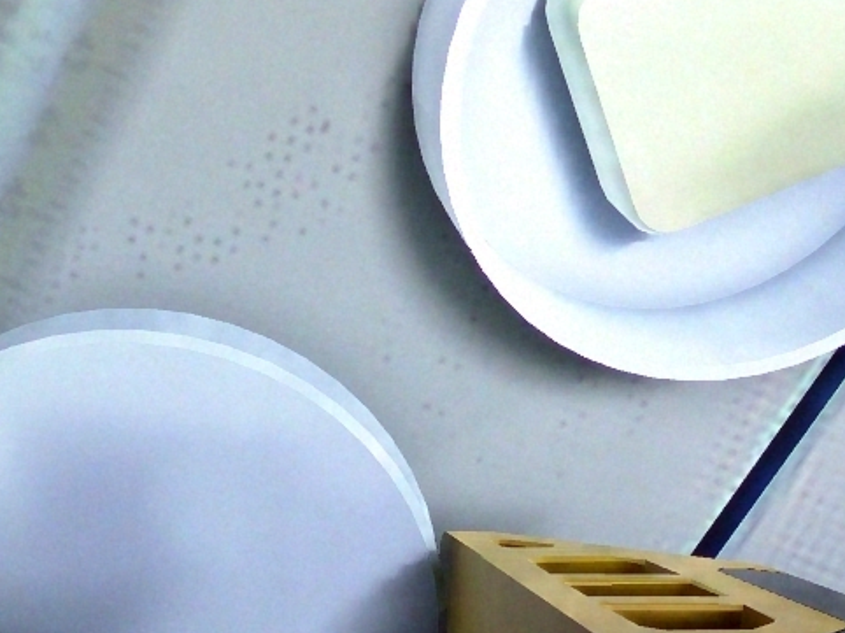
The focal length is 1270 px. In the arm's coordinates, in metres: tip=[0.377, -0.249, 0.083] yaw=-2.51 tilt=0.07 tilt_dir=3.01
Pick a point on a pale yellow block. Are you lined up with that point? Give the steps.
Pale yellow block: at (784, 86)
Where the gripper would land: (147, 471)
Offset right in the picture: about 0.072 m
Offset up in the picture: about 0.055 m
Picture right, in the arm's axes = (cos(yaw), sin(yaw)) = (cos(-2.51), sin(-2.51)) = (-0.807, -0.590)
Picture up, in the arm's axes = (-sin(yaw), cos(yaw)) = (0.590, -0.807)
Move = offset right * picture right + offset up * picture up = 0.072 * (-0.807, -0.590) + 0.055 * (0.590, -0.807) = (-0.026, -0.087) m
New position = tip + move = (0.377, -0.249) + (-0.026, -0.087) = (0.351, -0.336) m
Length of the move = sqrt((-0.026)^2 + (-0.087)^2) = 0.091 m
Lined up (within 0.02 m)? 0.091 >= 0.02, so no
